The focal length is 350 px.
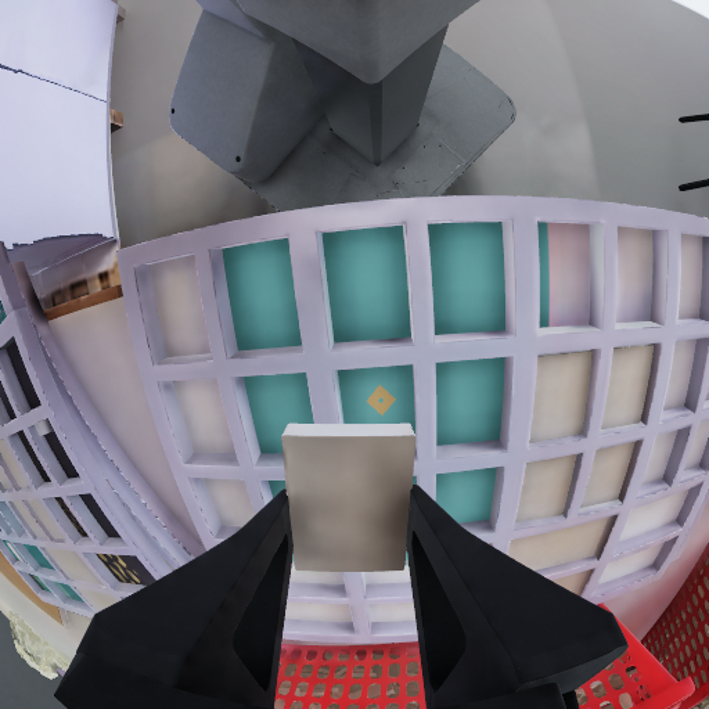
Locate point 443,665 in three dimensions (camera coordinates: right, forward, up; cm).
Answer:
(2.3, 6.3, -7.9)

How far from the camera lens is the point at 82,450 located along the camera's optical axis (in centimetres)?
19.8

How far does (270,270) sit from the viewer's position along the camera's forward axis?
173mm

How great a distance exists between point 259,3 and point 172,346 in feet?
0.88

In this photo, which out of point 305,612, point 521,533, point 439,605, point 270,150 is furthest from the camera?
point 270,150

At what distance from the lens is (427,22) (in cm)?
17.2

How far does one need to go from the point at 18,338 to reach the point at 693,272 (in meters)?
0.46

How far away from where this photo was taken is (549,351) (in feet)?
0.53

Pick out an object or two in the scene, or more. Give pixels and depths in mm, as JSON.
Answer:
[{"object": "red basket", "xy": [308, 652], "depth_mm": 305}, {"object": "beige tile", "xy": [326, 482], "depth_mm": 98}]

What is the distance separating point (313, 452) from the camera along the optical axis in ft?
0.32

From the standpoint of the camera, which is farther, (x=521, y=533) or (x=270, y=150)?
(x=270, y=150)

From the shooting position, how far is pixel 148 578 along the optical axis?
0.24 meters

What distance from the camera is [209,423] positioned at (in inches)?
7.95

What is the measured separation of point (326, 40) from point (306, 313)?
0.678 feet

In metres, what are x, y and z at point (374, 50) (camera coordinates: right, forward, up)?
(0.013, 0.168, 0.195)

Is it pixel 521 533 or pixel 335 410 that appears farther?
pixel 521 533

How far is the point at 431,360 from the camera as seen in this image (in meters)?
0.17

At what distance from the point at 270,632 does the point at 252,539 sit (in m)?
0.03
